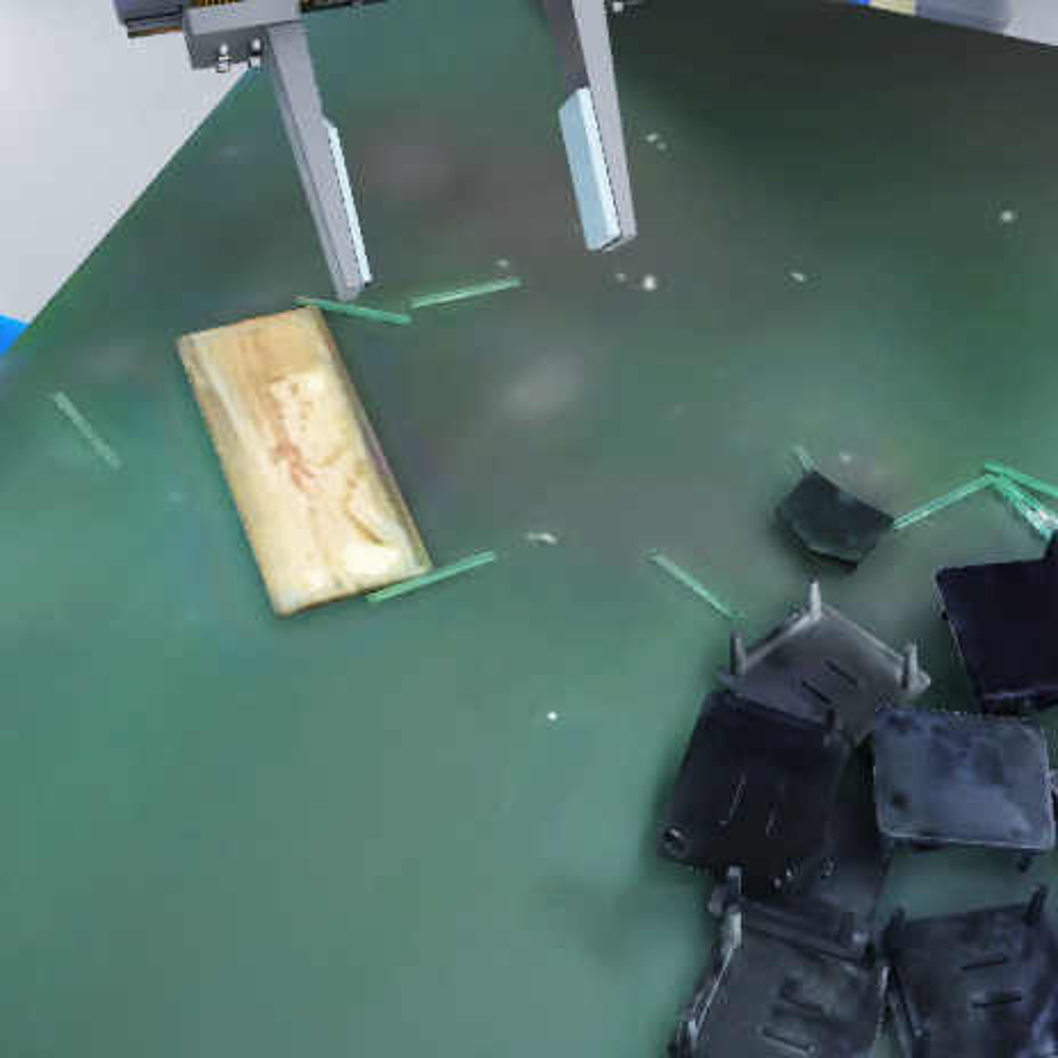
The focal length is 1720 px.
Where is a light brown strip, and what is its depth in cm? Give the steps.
Position in the image: (327, 548)
Opposite edges: (228, 483), (371, 430)
Apparent size = sqrt((371 - 228)^2 + (483 - 430)^2) = 153 px
Actual size ≈ 4.5 cm
Distance = focal length * actual size / apparent size = 1720 * 4.5 / 153 = 50.6 cm
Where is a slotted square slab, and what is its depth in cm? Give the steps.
Position in the image: (737, 1034)
Opposite edges: (695, 982), (870, 1046)
Apparent size = sqrt((870 - 695)^2 + (1046 - 982)^2) = 186 px
Actual size ≈ 4.4 cm
Distance = focal length * actual size / apparent size = 1720 * 4.4 / 186 = 40.7 cm
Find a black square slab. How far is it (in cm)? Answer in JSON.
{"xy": [1040, 625], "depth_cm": 46.2}
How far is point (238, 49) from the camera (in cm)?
43.3
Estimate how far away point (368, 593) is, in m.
0.49
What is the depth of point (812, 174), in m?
0.62
